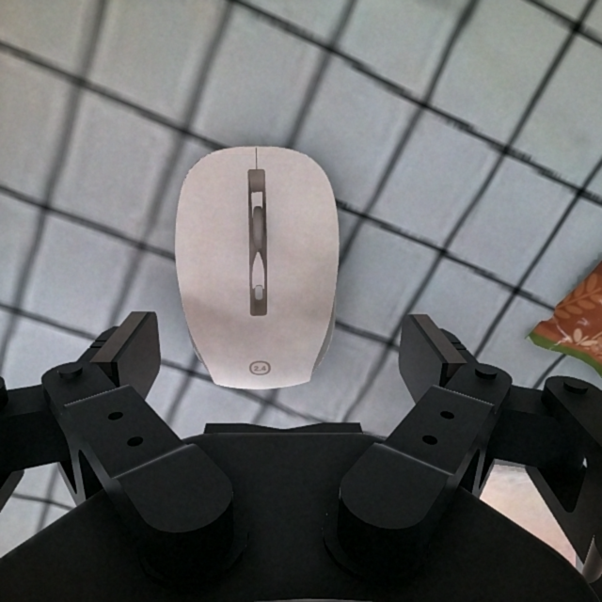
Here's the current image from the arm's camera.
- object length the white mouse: 0.091 m.
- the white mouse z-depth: 0.157 m.
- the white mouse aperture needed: 0.058 m.
